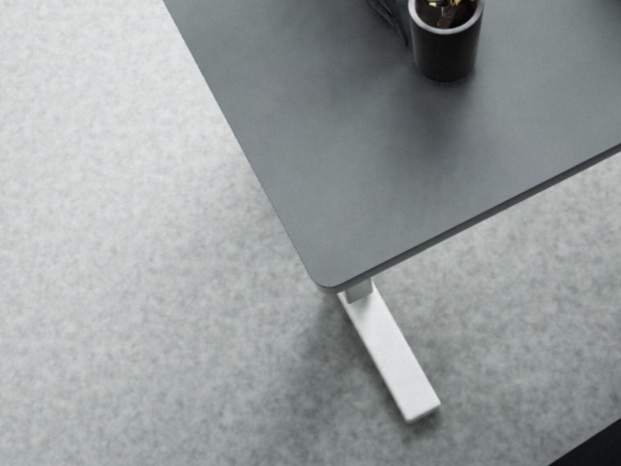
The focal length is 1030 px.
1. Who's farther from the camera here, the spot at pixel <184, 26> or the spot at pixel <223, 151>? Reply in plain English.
The spot at pixel <223, 151> is the farther one.
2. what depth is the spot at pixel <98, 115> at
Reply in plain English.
Approximately 222 centimetres.
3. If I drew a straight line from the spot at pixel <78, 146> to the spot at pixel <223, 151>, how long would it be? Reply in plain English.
Just about 32 centimetres.
